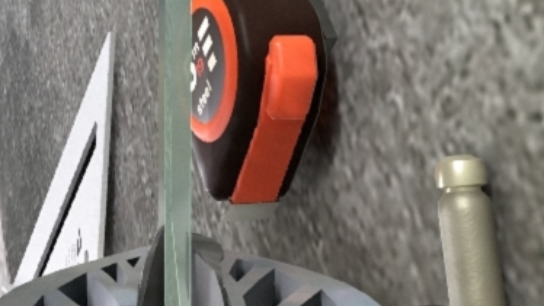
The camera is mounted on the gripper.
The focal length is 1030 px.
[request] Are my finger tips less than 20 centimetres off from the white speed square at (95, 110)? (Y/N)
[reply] N
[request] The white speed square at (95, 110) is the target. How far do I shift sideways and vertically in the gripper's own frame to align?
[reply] left by 3.5 centimetres, then down by 8.2 centimetres
